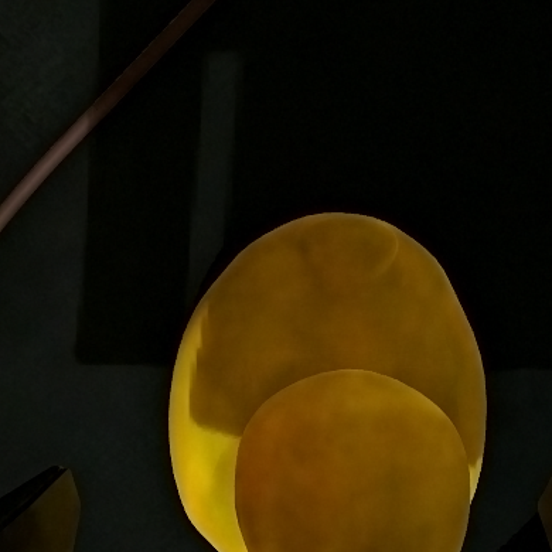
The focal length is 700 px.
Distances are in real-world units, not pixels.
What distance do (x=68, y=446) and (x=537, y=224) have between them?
0.111 m

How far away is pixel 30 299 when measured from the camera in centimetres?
14.9

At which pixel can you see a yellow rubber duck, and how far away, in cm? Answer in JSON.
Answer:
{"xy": [333, 402], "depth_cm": 9.4}

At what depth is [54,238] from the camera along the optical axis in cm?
14.9

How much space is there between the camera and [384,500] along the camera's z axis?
8.4 cm

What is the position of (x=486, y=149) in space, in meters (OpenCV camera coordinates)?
(0.044, -0.027, 0.152)

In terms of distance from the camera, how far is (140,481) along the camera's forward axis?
5.91 inches

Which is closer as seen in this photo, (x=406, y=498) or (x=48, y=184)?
(x=406, y=498)

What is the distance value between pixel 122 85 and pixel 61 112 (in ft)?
0.048

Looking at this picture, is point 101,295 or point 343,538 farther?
point 101,295

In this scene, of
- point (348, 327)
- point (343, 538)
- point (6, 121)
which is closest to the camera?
point (343, 538)

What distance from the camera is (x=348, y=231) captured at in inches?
4.44

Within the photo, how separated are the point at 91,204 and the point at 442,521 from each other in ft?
0.318

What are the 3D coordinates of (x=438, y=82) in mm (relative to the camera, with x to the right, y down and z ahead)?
(34, -41, 151)

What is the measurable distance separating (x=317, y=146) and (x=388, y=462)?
8.1 centimetres

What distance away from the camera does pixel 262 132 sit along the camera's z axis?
0.492ft

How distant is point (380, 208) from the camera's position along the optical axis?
0.151m

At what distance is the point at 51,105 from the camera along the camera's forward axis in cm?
14.8
